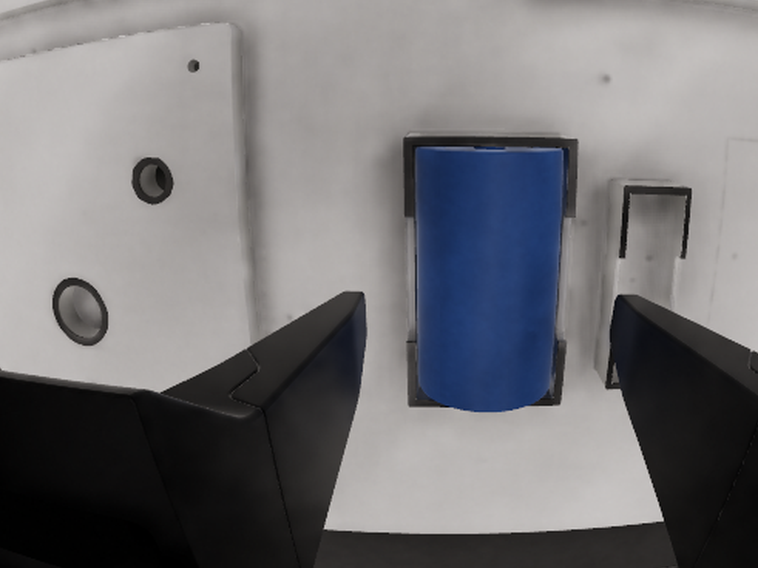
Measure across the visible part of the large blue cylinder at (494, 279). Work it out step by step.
Actual span: about 3.1 cm
Edge pixels: (417, 279), (556, 279)
Span in the image = 556 - 417 = 139 px
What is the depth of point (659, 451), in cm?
8.5
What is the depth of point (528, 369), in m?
0.123
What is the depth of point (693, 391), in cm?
7.6
